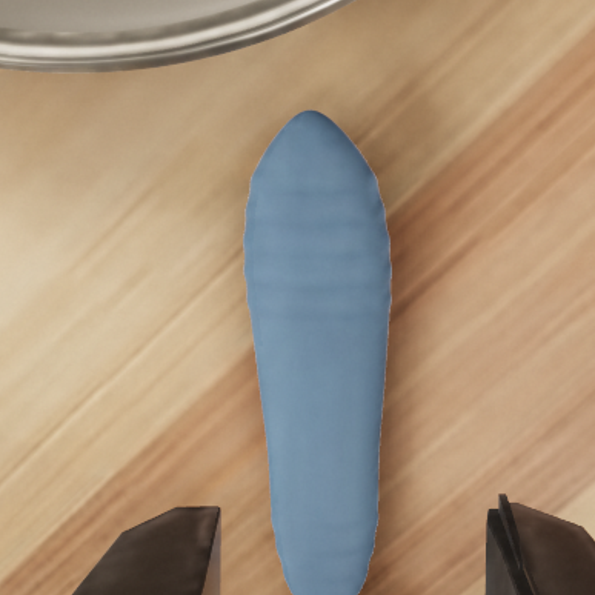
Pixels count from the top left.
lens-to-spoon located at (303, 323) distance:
12.7 centimeters
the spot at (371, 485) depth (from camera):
14.0 centimeters
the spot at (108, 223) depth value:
13.5 centimeters
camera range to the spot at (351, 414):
13.5 centimeters
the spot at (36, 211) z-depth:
13.5 centimeters
